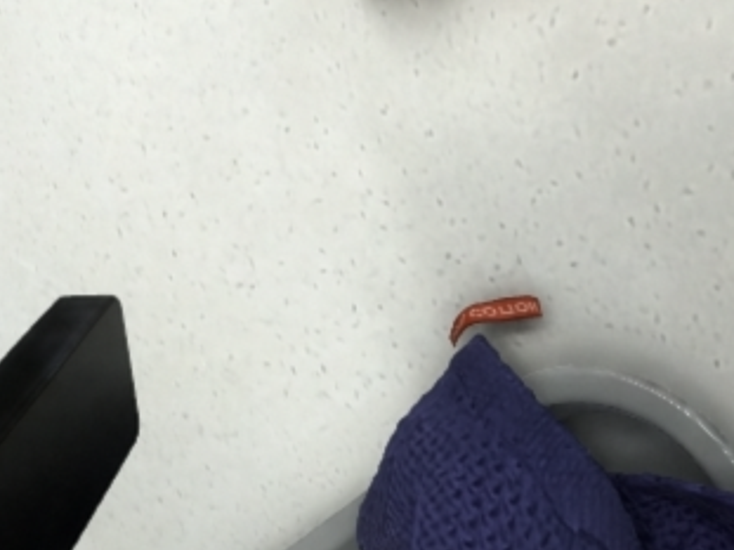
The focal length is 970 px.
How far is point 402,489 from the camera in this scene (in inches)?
13.35

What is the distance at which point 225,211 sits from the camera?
1.352 ft

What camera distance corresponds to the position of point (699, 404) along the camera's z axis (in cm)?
31.0

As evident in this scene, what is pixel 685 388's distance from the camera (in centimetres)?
31.2

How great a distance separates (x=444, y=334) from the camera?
14.29 inches

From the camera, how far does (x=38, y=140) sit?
0.469 metres

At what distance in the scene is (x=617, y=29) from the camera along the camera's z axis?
29.4 cm

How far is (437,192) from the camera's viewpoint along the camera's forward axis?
0.349 m

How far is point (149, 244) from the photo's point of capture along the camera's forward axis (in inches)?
17.45
